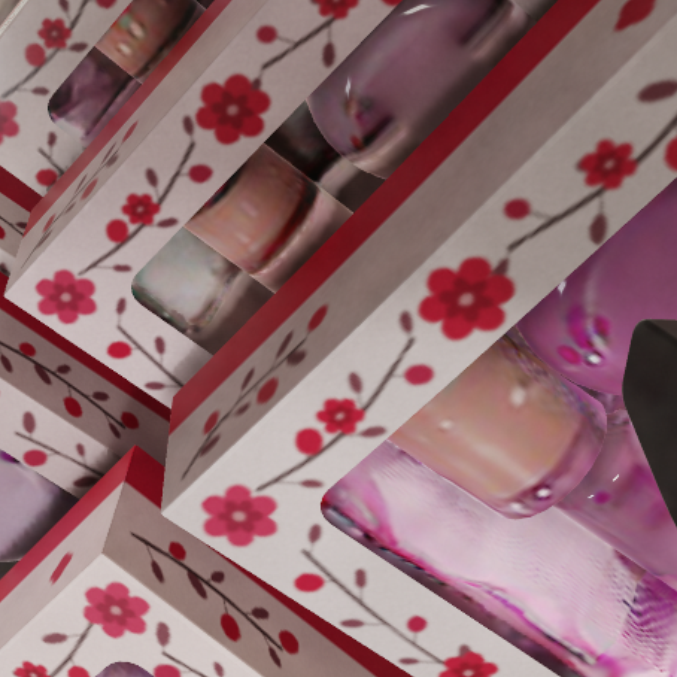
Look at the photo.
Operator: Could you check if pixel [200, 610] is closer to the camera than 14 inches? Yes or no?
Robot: yes
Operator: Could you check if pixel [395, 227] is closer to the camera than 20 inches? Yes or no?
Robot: yes
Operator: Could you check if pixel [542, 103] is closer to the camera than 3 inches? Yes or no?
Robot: no
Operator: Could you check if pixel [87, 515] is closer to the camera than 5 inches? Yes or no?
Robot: no
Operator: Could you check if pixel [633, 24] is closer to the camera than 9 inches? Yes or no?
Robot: yes
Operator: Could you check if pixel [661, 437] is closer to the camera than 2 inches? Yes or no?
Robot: no
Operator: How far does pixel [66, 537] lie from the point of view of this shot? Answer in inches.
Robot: 11.0 inches
